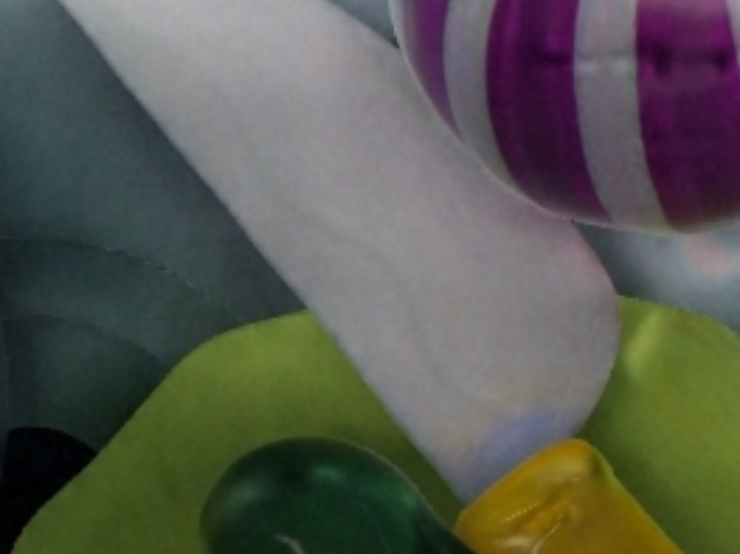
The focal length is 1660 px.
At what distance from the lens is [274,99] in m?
0.17

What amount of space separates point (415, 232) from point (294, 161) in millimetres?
14

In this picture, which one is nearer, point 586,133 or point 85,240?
point 586,133

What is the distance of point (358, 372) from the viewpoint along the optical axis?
0.17 metres

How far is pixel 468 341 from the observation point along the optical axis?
0.547ft

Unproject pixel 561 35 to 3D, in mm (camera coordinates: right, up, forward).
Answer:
(15, 20, 133)

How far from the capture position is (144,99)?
0.555ft

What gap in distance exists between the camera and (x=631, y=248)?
177 millimetres

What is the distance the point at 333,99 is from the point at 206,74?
0.043 ft

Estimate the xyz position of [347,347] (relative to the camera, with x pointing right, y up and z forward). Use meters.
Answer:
(-0.002, -0.007, 0.167)

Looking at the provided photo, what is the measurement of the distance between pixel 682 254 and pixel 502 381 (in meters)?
0.03

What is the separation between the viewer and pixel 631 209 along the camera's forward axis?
0.14 meters

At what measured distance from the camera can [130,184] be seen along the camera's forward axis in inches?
7.03

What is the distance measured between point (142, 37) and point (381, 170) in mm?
28

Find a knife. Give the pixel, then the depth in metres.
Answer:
[471, 299], 0.167 metres

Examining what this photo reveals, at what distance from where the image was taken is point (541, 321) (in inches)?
6.56

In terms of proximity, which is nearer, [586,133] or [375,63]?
[586,133]

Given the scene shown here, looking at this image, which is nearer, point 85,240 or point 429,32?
point 429,32
